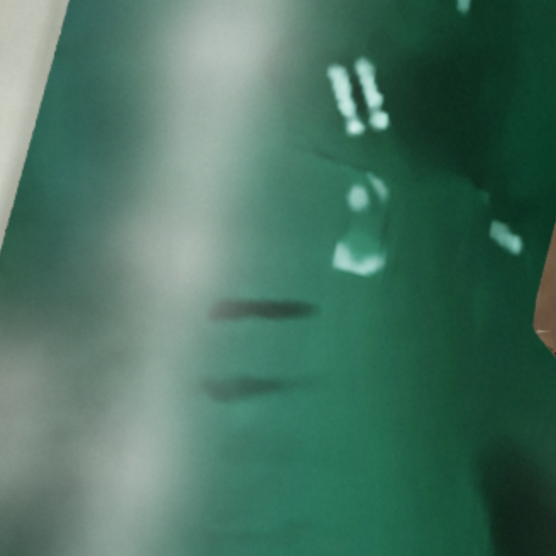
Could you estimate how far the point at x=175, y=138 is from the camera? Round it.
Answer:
21 cm
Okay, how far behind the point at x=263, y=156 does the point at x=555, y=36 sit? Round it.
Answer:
5 cm
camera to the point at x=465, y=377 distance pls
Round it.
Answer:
25 cm
